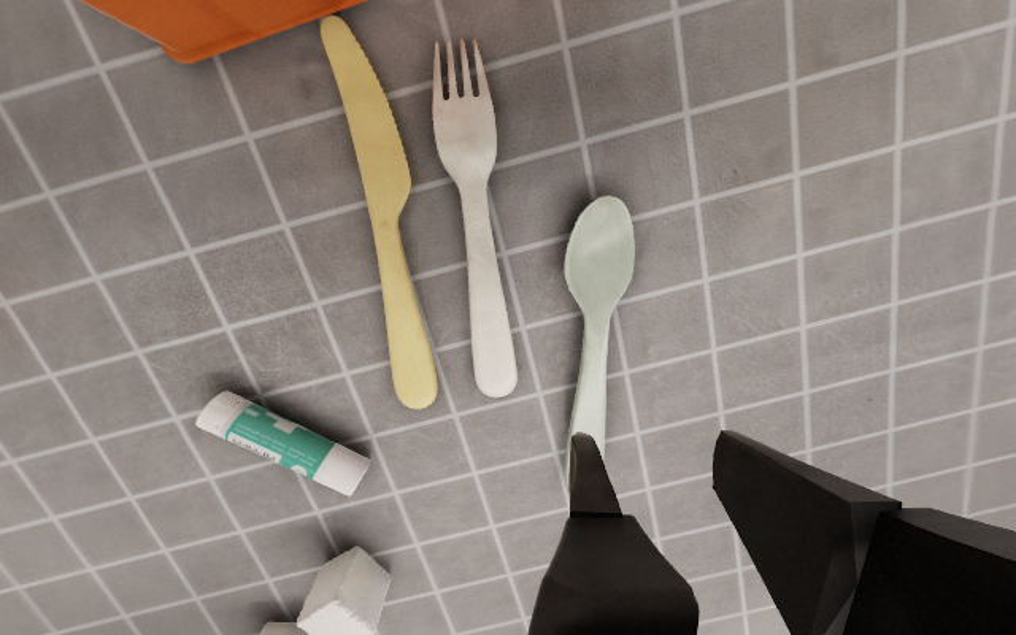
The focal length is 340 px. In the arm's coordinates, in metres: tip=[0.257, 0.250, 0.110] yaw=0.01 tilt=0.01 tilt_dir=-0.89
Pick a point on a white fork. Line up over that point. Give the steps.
White fork: at (477, 134)
Where the gripper would land: (598, 381)
Offset right in the picture ≈ -0.058 m
Offset up in the picture ≈ 0.112 m
Picture right, in the arm's axes = (cos(yaw), sin(yaw)) = (cos(0.01), sin(0.01)) = (1.000, 0.010)
Picture up, in the arm's axes = (-sin(yaw), cos(yaw)) = (-0.010, 1.000)
Move = offset right * picture right + offset up * picture up = -0.058 * (1.000, 0.010) + 0.112 * (-0.010, 1.000) = (-0.059, 0.111) m
New position = tip + move = (0.257, 0.250) + (-0.059, 0.111) = (0.198, 0.361) m
Length of the move = sqrt((-0.059)^2 + 0.111^2) = 0.126 m
Lined up to begin with (within 0.02 m)? 0.126 >= 0.02, so no
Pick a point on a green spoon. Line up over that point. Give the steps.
Green spoon: at (591, 272)
Where the gripper would land: (598, 381)
Offset right in the picture ≈ -0.004 m
Offset up in the picture ≈ 0.054 m
Picture right, in the arm's axes = (cos(yaw), sin(yaw)) = (cos(0.01), sin(0.01)) = (1.000, 0.010)
Picture up, in the arm's axes = (-sin(yaw), cos(yaw)) = (-0.010, 1.000)
Move = offset right * picture right + offset up * picture up = -0.004 * (1.000, 0.010) + 0.054 * (-0.010, 1.000) = (-0.005, 0.054) m
New position = tip + move = (0.257, 0.250) + (-0.005, 0.054) = (0.252, 0.304) m
Length of the move = sqrt((-0.005)^2 + 0.054^2) = 0.054 m
Lined up to begin with (within 0.02 m)? 0.054 >= 0.02, so no
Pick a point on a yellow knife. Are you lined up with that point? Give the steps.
Yellow knife: at (383, 175)
Where the gripper would land: (598, 381)
Offset right in the picture ≈ -0.100 m
Offset up in the picture ≈ 0.098 m
Picture right, in the arm's axes = (cos(yaw), sin(yaw)) = (cos(0.01), sin(0.01)) = (1.000, 0.010)
Picture up, in the arm's axes = (-sin(yaw), cos(yaw)) = (-0.010, 1.000)
Move = offset right * picture right + offset up * picture up = -0.100 * (1.000, 0.010) + 0.098 * (-0.010, 1.000) = (-0.101, 0.097) m
New position = tip + move = (0.257, 0.250) + (-0.101, 0.097) = (0.156, 0.347) m
Length of the move = sqrt((-0.101)^2 + 0.097^2) = 0.140 m
Lined up (within 0.02 m)? 0.140 >= 0.02, so no
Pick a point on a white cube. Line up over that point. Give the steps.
White cube: at (351, 597)
Where the gripper would land: (598, 381)
Offset right in the picture ≈ -0.129 m
Offset up in the picture ≈ -0.113 m
Picture right, in the arm's axes = (cos(yaw), sin(yaw)) = (cos(0.01), sin(0.01)) = (1.000, 0.010)
Picture up, in the arm's axes = (-sin(yaw), cos(yaw)) = (-0.010, 1.000)
Move = offset right * picture right + offset up * picture up = -0.129 * (1.000, 0.010) + (-0.113) * (-0.010, 1.000) = (-0.128, -0.114) m
New position = tip + move = (0.257, 0.250) + (-0.128, -0.114) = (0.129, 0.136) m
Length of the move = sqrt((-0.128)^2 + (-0.114)^2) = 0.171 m
Lined up to begin with (within 0.02 m)? 0.171 >= 0.02, so no
